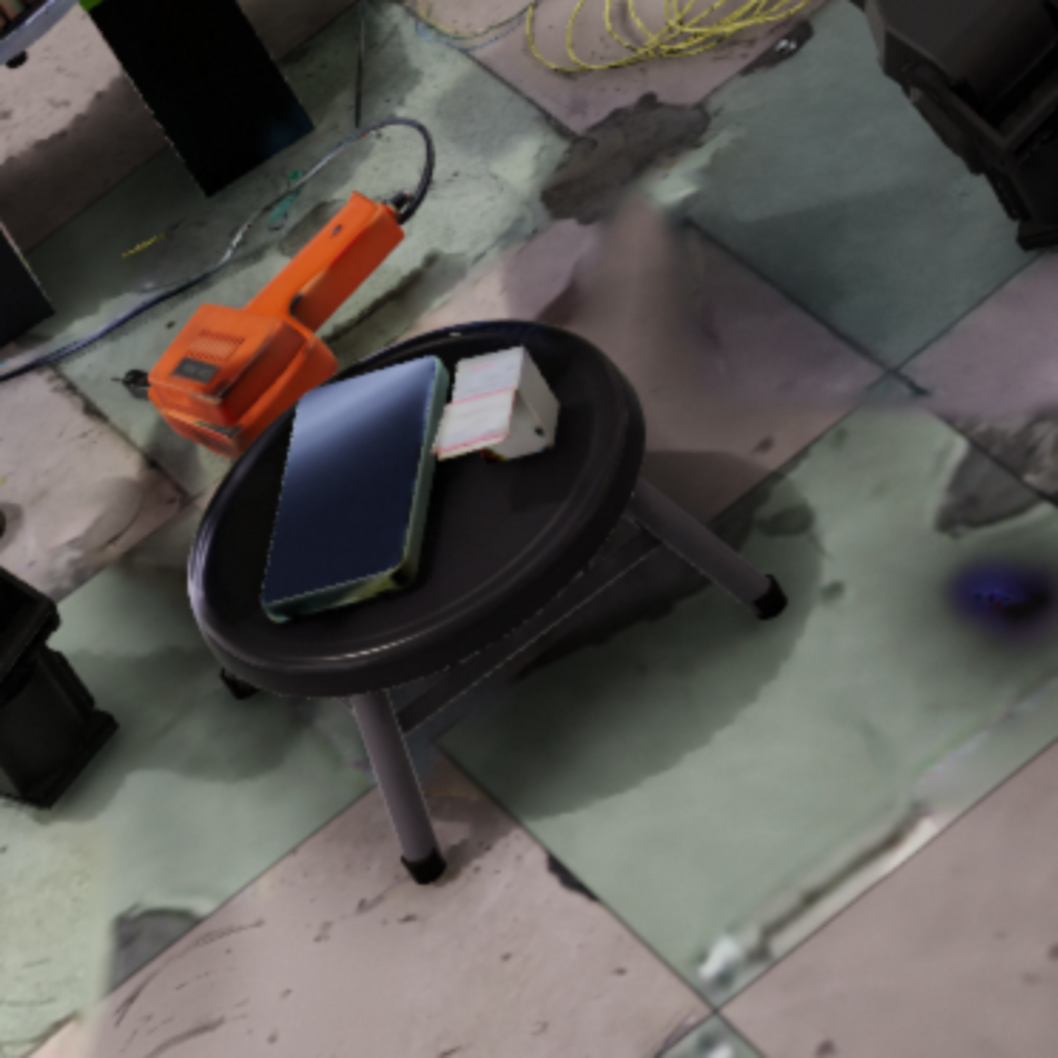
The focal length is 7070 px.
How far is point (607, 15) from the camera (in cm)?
400.4
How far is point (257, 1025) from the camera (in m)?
3.502
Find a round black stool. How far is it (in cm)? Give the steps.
Location: (538, 519)
Edge pixels: (294, 696), (645, 424)
Span in the image = √((645 − 294)² + (696 − 424)²) = 444 px
Real span ≈ 22.2 cm
Distance = focal length × real span / span in the image = 7070 × 22.2 / 444 = 353.5 cm
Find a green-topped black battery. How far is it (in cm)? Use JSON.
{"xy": [226, 98], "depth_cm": 404.1}
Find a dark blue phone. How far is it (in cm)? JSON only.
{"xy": [359, 467], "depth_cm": 357.0}
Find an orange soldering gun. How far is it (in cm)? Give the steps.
Location: (203, 371)
Edge pixels: (168, 423), (403, 232)
Span in the image = √((403 − 168)² + (423 − 232)²) = 303 px
Real span ≈ 16.8 cm
Distance = focal length × real span / span in the image = 7070 × 16.8 / 303 = 392.0 cm
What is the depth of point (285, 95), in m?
4.051
